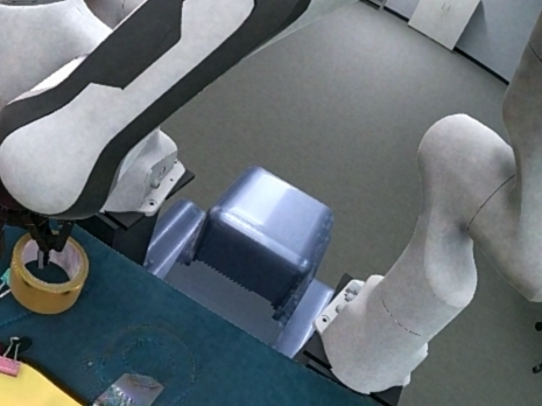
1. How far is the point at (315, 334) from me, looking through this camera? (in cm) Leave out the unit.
67.7
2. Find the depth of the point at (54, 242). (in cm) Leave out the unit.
49.7
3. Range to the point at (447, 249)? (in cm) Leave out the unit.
52.3
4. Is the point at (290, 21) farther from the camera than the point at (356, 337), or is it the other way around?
point at (356, 337)
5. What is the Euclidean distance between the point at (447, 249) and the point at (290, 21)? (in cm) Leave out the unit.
38.3
